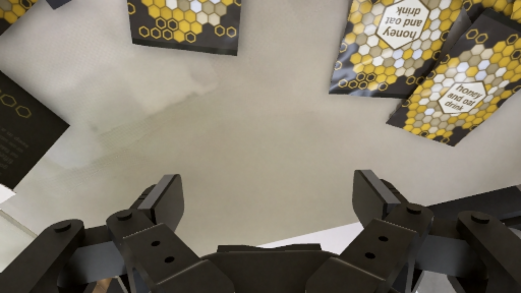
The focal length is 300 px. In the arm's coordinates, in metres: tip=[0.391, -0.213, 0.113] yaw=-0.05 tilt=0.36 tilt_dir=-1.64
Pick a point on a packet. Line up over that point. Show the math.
Packet: at (460, 101)
Spot straight below the gripper: (265, 87)
Error right in the picture ~ 0.155 m
Error up in the picture ~ -0.012 m
Picture right, in the arm's axes = (cos(yaw), sin(yaw)) = (cos(-0.05), sin(-0.05)) = (0.999, -0.050)
Picture up, in the arm's axes = (-sin(yaw), cos(yaw)) = (0.050, 0.999)
Move = error right * picture right + error up * picture up = 0.155 * (0.999, -0.050) + (-0.012) * (0.050, 0.999) = (0.154, -0.020) m
Goal = tip + move = (0.391, -0.213) + (0.154, -0.020) = (0.545, -0.233) m
Distance to move = sqrt(0.154**2 + (-0.020)**2) = 0.155 m
Already lined up (within 0.02 m)? 0.155 >= 0.02, so no
